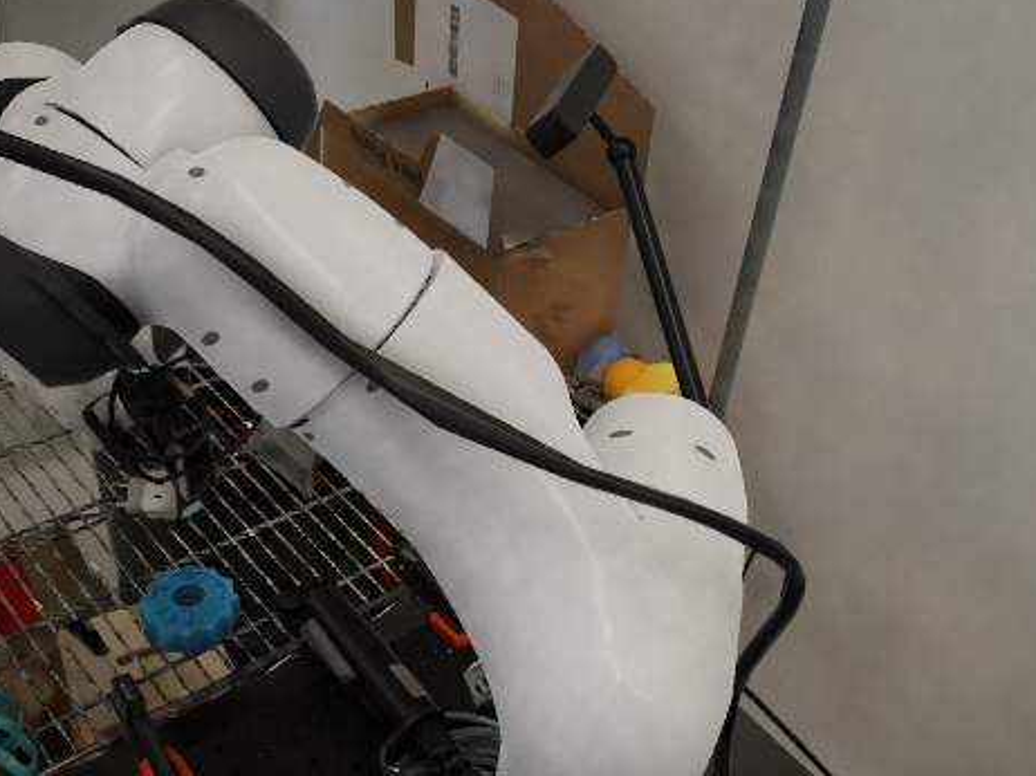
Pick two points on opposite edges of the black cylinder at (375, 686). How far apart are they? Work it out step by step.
True span ~ 4.1 cm
Endpoints: (361, 698), (403, 664)
Span in pixels = sqrt((403 - 361)**2 + (698 - 664)**2) = 54 px
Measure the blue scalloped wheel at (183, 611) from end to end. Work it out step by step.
True span ~ 8.4 cm
Endpoints: (139, 611), (239, 611)
Span in pixels = 239 - 139 = 100 px
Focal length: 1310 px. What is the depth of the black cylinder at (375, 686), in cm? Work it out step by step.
Depth = focal length * true span / span in pixels = 1310 * 4.1 / 54 = 99.5 cm
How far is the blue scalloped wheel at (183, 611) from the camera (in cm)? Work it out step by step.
Depth = focal length * true span / span in pixels = 1310 * 8.4 / 100 = 110.0 cm
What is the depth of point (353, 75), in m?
1.990
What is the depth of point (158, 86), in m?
0.619
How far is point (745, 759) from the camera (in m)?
1.075
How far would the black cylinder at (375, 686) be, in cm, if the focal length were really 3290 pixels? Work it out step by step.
Depth = focal length * true span / span in pixels = 3290 * 4.1 / 54 = 249.8 cm
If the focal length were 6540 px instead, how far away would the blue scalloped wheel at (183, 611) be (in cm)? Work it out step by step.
Depth = focal length * true span / span in pixels = 6540 * 8.4 / 100 = 549.4 cm
